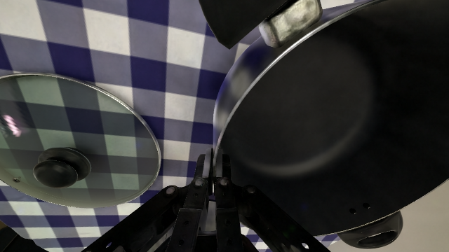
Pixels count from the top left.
camera to the glass pot lid located at (101,141) distance pls
Measure in mm. Tell me briefly.
The range from the camera to the glass pot lid located at (101,141) is 226 mm.
Tell me which way, left or right, the TCP should go for the glass pot lid located at (101,141). Tell me briefly.
In this image, the glass pot lid located at (101,141) sits on the gripper's left.
